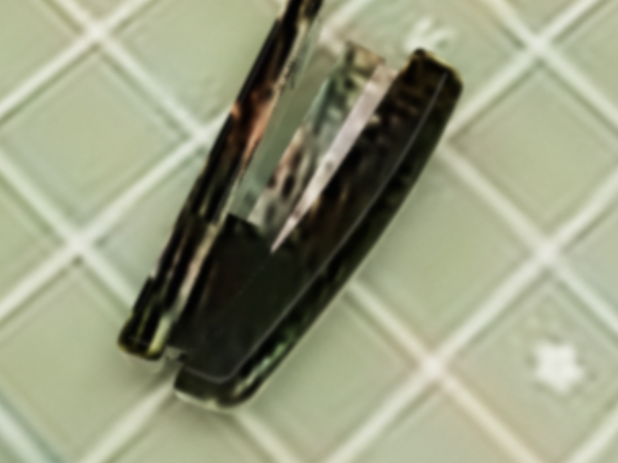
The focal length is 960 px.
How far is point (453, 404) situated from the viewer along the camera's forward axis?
0.27 meters

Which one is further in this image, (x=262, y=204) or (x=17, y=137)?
(x=17, y=137)

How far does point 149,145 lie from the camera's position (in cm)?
29.0

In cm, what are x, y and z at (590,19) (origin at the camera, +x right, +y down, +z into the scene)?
(9.1, -6.8, 31.1)

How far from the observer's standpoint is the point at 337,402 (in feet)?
0.88

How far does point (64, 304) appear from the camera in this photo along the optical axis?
0.900 feet

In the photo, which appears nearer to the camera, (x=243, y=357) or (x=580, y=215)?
(x=243, y=357)

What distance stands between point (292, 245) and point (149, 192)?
0.186ft

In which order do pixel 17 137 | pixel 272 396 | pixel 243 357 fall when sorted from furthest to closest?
pixel 17 137 → pixel 272 396 → pixel 243 357

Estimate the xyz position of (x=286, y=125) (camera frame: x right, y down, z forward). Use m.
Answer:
(-0.007, -0.032, 0.294)

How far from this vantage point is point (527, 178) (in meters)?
0.29

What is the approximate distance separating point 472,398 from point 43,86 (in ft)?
0.52

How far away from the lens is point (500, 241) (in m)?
0.29

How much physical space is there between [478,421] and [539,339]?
3.1cm

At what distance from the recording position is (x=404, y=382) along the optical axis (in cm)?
27.2

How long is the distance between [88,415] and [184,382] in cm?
4.0

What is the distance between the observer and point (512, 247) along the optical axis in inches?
11.24
